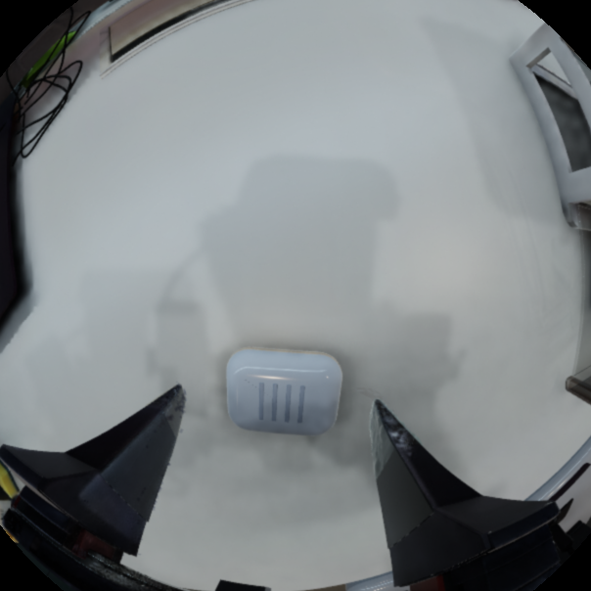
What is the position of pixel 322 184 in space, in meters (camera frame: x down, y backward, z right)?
(-0.056, -0.120, 0.013)

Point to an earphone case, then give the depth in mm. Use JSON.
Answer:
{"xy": [262, 398], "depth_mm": 108}

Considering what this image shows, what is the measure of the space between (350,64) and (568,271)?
8.51 inches

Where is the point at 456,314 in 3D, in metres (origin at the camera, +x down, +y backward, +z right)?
(0.010, -0.124, 0.090)

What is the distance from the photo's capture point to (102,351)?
0.133 metres

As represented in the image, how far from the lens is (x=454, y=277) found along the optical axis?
0.400ft

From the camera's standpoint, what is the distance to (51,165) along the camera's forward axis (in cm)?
12.2

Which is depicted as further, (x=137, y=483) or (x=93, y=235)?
(x=93, y=235)

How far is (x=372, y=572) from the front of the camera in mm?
150

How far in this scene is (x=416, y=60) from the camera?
10.9 cm

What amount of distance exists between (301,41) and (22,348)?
33.7cm

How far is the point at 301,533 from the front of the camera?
0.142 metres

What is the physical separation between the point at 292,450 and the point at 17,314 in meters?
0.264

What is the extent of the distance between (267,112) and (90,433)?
26.3 centimetres

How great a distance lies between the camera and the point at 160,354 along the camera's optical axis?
131 millimetres

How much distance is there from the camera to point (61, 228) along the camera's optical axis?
12.6 cm

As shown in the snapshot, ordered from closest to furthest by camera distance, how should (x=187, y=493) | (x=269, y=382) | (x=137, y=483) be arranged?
(x=137, y=483) < (x=269, y=382) < (x=187, y=493)

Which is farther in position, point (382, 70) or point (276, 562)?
point (276, 562)
